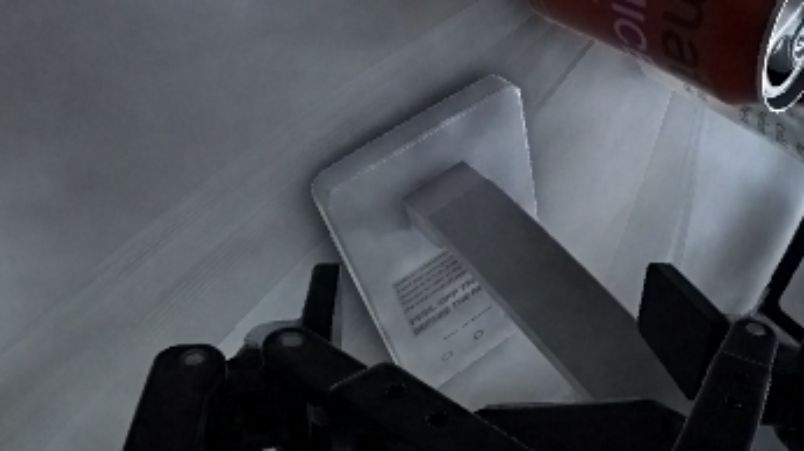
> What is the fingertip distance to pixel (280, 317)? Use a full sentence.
The distance separating pixel (280, 317) from the fingertips is 141mm.
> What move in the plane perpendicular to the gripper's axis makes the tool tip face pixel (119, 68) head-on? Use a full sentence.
The alignment correction needed for pixel (119, 68) in the gripper frame is 119mm to the left and 60mm up.
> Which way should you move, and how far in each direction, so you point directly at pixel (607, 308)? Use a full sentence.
Aligning the claw with pixel (607, 308) in the tool frame takes 51mm to the right and 26mm down.
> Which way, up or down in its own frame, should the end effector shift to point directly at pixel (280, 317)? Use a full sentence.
In gripper coordinates, pointing straight at pixel (280, 317) requires the gripper to move down.
